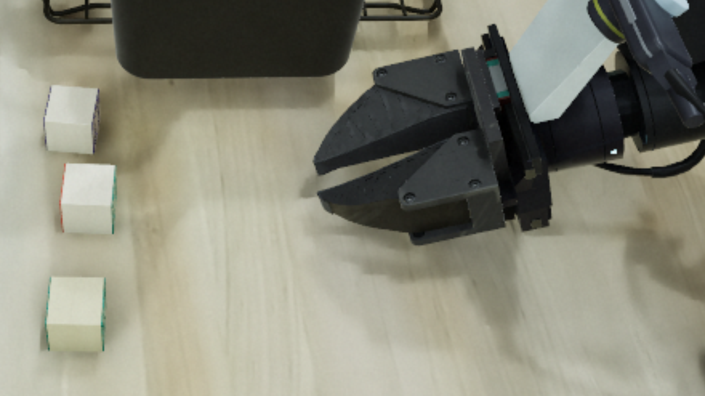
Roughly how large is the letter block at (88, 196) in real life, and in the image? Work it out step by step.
Physical span ≈ 4.1 cm
Edges: (88, 163), (88, 233)
Span in pixels = 233 - 163 = 70 px
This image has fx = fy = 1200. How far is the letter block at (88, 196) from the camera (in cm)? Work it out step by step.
Depth = focal length × physical span / span in pixels = 1200 × 4.1 / 70 = 70.3 cm
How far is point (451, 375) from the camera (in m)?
0.65
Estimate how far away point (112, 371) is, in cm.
64.4
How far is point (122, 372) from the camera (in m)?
0.64
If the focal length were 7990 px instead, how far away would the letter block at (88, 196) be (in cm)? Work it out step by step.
Depth = focal length × physical span / span in pixels = 7990 × 4.1 / 70 = 468.0 cm
